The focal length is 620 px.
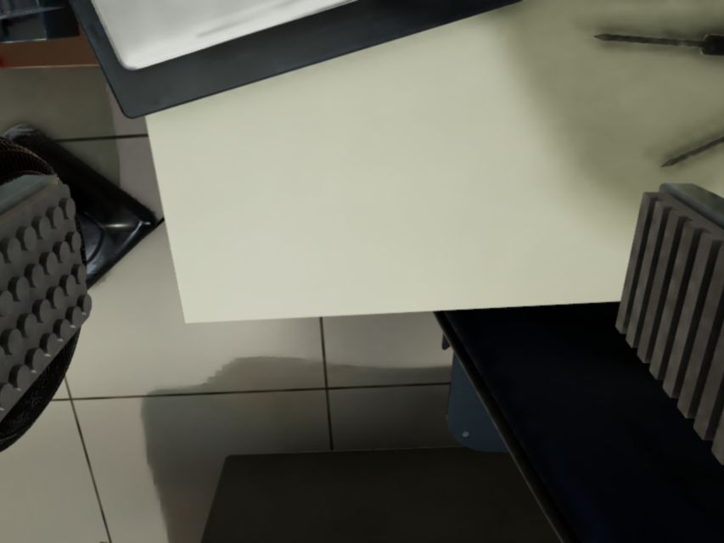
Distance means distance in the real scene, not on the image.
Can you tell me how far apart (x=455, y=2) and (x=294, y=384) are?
1.106 m

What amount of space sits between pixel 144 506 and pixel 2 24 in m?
1.165

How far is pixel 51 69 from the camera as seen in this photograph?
1.093m

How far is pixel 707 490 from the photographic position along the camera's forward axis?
14.47 inches

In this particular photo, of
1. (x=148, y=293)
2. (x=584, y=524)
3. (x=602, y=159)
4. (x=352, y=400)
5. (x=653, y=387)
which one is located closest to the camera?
(x=584, y=524)

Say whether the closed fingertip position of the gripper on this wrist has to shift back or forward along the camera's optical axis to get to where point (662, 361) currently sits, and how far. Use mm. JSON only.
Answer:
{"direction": "back", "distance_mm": 22}

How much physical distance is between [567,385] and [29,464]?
4.660 ft

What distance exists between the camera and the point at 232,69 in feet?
1.155

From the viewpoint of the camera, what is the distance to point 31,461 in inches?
56.60

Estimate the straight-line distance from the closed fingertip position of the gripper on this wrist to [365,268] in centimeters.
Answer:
33.2

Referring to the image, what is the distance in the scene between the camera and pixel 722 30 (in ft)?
1.241

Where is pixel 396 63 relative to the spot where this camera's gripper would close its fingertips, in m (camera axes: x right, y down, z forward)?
(0.022, -0.120, 0.278)

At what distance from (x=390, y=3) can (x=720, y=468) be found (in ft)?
1.090

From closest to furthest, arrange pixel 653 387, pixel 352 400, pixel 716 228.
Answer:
pixel 716 228, pixel 653 387, pixel 352 400

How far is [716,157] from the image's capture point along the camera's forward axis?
0.409 m

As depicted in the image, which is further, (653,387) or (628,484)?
(653,387)

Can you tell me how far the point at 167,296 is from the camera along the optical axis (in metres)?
1.270

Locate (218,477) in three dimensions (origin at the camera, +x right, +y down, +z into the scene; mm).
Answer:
(-337, 483, 1457)

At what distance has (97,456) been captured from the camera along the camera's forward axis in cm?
143.3

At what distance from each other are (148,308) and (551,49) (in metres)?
1.079

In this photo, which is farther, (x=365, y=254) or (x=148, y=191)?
(x=148, y=191)

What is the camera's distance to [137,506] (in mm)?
1492

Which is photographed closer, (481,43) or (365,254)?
(481,43)

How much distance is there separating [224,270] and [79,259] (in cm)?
34.8

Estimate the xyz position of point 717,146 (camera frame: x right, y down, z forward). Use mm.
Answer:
(226, -80, 406)

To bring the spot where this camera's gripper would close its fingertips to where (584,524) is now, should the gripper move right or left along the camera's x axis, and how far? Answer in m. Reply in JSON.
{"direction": "right", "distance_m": 0.127}

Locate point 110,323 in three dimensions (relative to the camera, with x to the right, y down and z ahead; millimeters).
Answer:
(-528, 110, 1295)
